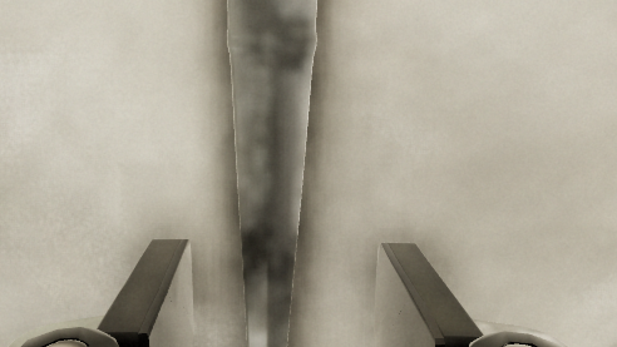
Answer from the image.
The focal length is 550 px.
The small fork @ (279, 65) lies at roughly 10 centimetres from the camera.
The range from the camera to point (58, 317) is 11 centimetres.
The camera sees point (38, 269) at a depth of 11 centimetres.
